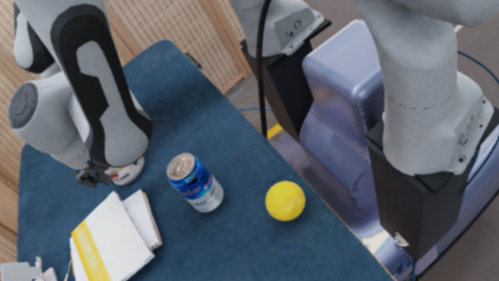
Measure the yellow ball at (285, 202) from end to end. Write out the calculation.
True span ≈ 6.3 cm
Opposite edges: (285, 180), (285, 220)
Apparent span = 220 - 180 = 40 px
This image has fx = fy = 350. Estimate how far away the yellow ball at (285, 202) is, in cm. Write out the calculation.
Depth = focal length * true span / apparent span = 350 * 6.3 / 40 = 55.1 cm
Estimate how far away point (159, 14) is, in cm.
168.1
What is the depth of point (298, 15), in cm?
82.9
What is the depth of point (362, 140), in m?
0.708
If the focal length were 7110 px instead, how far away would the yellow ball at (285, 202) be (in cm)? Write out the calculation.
Depth = focal length * true span / apparent span = 7110 * 6.3 / 40 = 1119.8 cm
